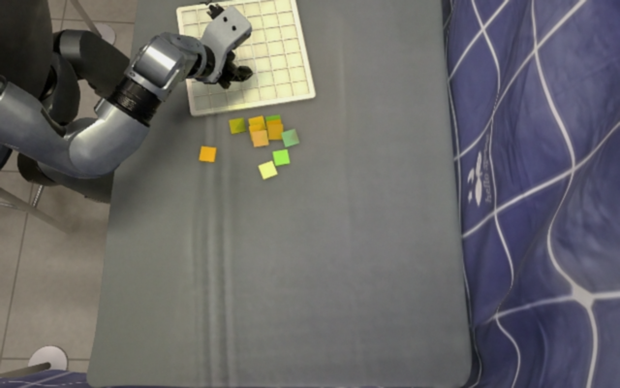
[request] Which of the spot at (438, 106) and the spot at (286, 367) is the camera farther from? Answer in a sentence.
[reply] Of the spot at (438, 106) and the spot at (286, 367), the one farther from the camera is the spot at (438, 106).
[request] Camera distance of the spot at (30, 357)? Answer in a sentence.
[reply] The distance between the camera and the spot at (30, 357) comes out to 1345 millimeters.
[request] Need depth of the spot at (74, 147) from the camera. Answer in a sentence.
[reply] The distance from the camera to the spot at (74, 147) is 519 millimeters.
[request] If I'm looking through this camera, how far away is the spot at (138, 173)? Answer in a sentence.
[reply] The image puts the spot at (138, 173) at a depth of 751 millimeters.
